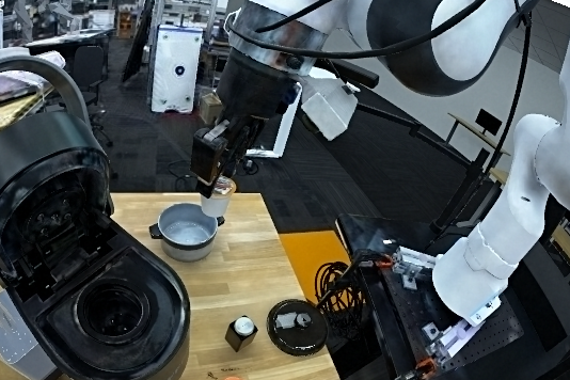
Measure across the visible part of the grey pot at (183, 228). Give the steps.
True span ~ 12.7 cm
Opposite edges: (158, 217), (213, 245)
Apparent span = sqrt((213 - 158)**2 + (245 - 217)**2) = 62 px
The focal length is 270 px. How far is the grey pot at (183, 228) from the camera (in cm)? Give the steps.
Distance from the camera = focal length * true span / apparent span = 270 * 12.7 / 62 = 55.3 cm
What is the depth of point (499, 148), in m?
0.35
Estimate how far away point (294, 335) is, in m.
0.44
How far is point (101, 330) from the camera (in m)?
0.18
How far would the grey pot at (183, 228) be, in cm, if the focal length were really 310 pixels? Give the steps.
Distance from the camera = focal length * true span / apparent span = 310 * 12.7 / 62 = 63.5 cm
